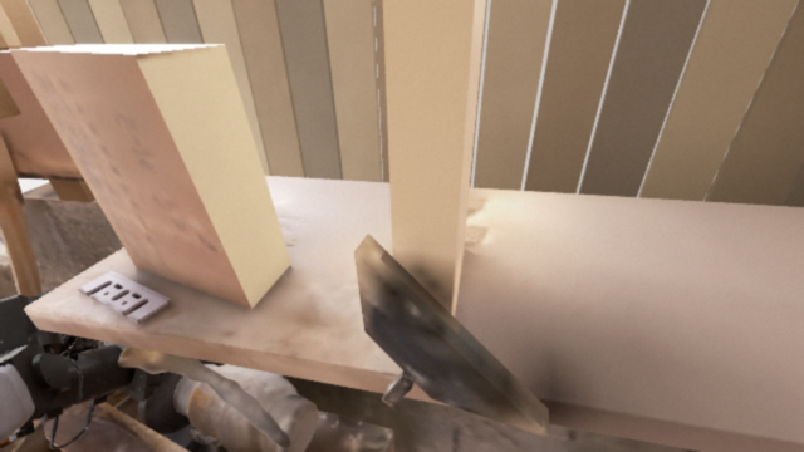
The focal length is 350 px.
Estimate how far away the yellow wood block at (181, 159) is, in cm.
24.4
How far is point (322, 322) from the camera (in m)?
0.29
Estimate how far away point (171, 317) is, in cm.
29.9
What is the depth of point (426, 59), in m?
0.15
